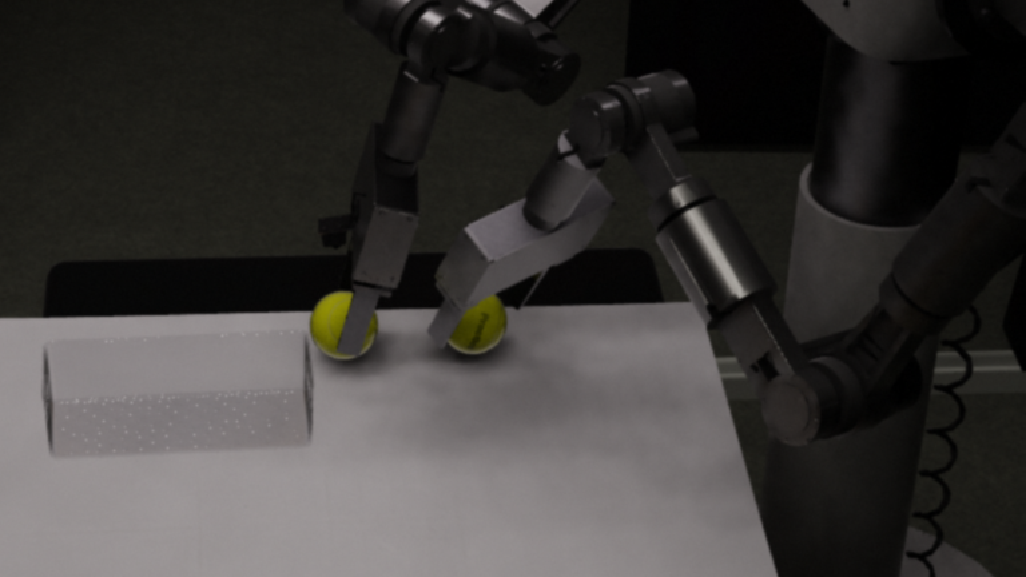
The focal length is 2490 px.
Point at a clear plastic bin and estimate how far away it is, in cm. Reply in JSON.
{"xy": [112, 416], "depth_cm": 232.4}
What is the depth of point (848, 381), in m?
2.146
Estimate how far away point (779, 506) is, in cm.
263.9
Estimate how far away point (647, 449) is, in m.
2.370
